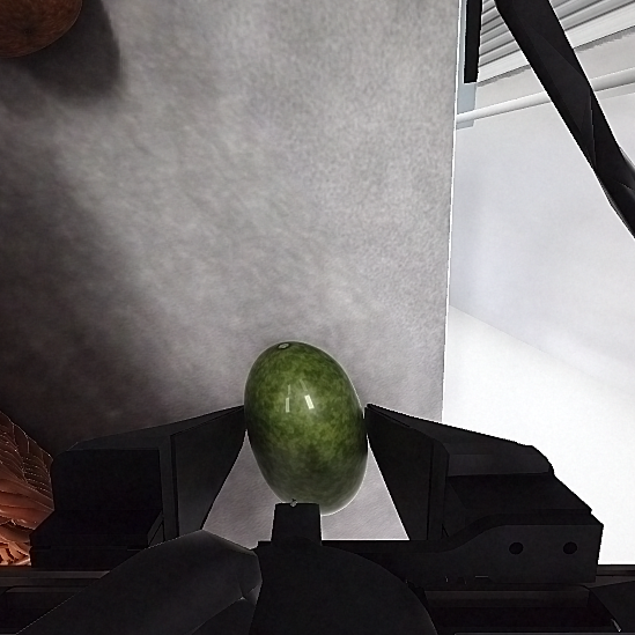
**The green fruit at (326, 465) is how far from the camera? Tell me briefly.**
The depth is 12.6 cm.

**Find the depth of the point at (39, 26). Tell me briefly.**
Estimated at 8.4 cm.

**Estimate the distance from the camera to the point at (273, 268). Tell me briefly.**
Looks like 16.6 cm.

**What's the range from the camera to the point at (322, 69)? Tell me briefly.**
The camera is 13.6 cm from the point at (322, 69).

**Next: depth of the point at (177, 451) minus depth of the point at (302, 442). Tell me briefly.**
Estimated -3.3 cm.

